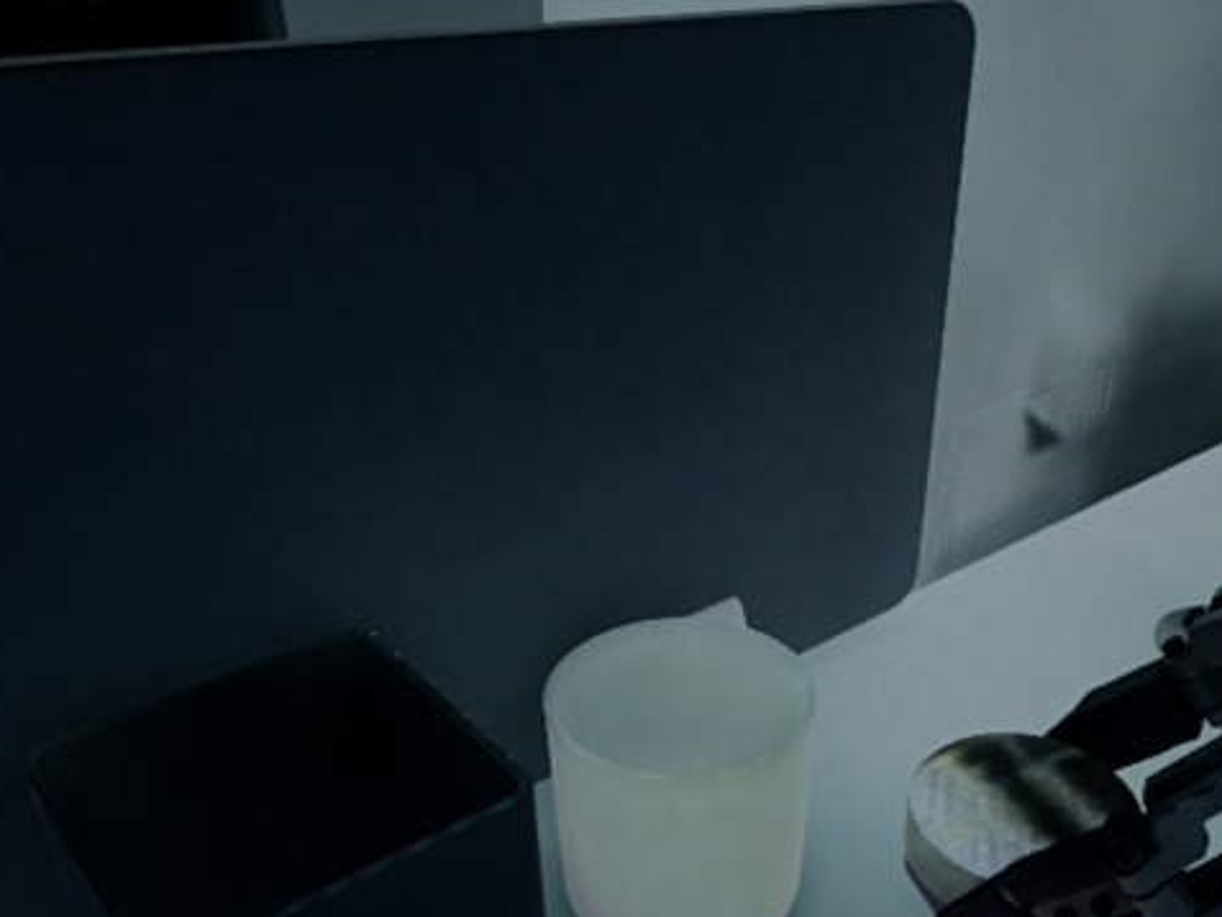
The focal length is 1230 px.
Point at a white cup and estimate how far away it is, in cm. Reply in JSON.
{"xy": [698, 703], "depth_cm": 41.1}
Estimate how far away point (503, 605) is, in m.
0.377
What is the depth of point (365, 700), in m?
0.335
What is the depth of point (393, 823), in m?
0.359
